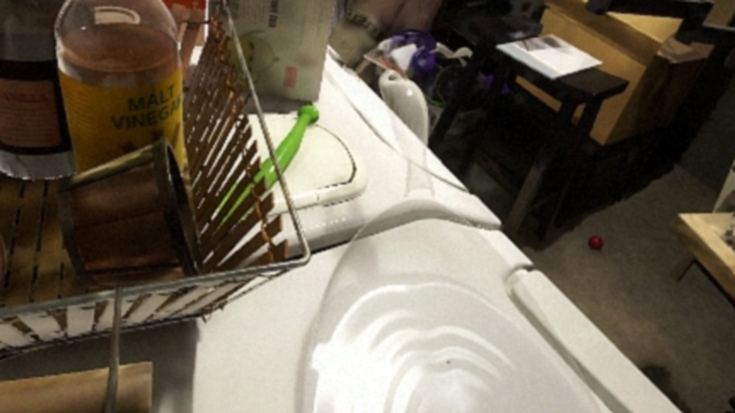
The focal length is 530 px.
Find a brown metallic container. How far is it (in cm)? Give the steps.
Position in the image: (132, 214)
Edge pixels: (111, 160), (142, 283)
Size in pixels = sqrt((142 - 111)**2 + (283 - 160)**2) = 127 px
Real size ~ 6.9 cm
Distance = focal length * real size / size in pixels = 530 * 6.9 / 127 = 28.8 cm
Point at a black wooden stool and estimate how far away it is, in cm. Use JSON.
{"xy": [606, 84], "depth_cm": 147.1}
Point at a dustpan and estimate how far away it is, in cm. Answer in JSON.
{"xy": [406, 297], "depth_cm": 39.5}
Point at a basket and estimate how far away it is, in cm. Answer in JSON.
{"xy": [98, 396], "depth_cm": 15.8}
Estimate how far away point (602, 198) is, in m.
2.099
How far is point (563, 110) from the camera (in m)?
1.462
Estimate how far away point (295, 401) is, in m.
0.314
